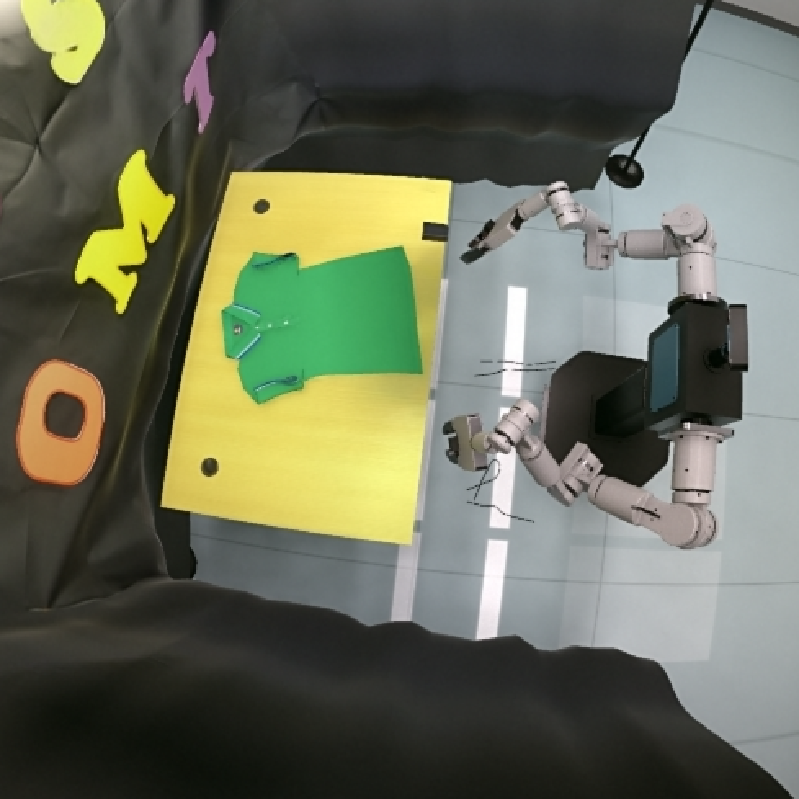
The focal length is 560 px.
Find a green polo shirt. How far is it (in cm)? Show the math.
Location: (365, 301)
Edges: (224, 331), (416, 311)
Apparent size = sqrt((416 - 224)^2 + (331 - 311)^2) = 193 px
Physical size ≈ 61.0 cm
Depth = focal length * physical size / apparent size = 560 * 61.0 / 193 = 177.0 cm
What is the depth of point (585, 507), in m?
2.26
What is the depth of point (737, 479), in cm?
225.6
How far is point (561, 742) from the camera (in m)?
0.91
